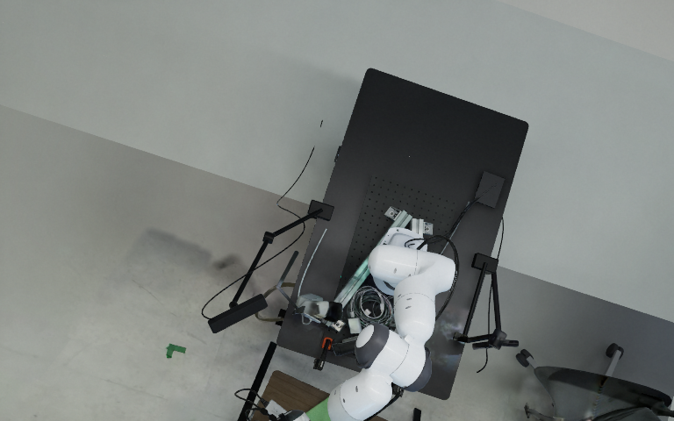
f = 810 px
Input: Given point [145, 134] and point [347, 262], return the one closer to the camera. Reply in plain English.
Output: That's point [347, 262].
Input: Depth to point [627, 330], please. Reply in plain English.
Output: 3.52 metres or so.
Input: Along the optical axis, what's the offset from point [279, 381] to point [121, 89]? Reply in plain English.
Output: My estimate is 0.77 metres.
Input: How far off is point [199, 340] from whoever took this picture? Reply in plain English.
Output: It's about 3.32 metres away.
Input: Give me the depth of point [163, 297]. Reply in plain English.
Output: The camera is 3.32 metres from point [163, 297].
